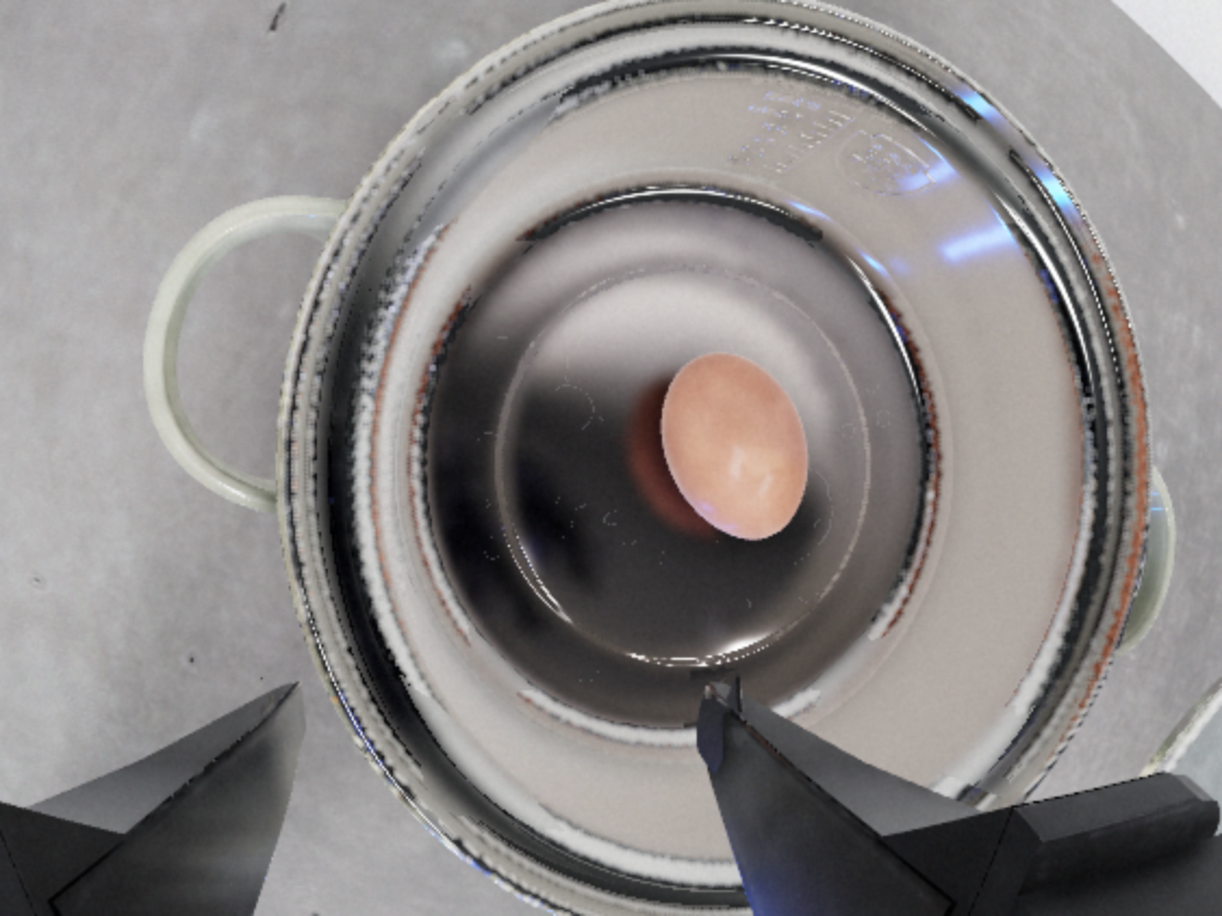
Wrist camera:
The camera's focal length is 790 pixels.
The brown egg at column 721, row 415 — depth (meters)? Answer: About 0.211 m from the camera.
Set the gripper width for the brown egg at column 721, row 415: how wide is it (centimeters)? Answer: About 4.2 cm across.
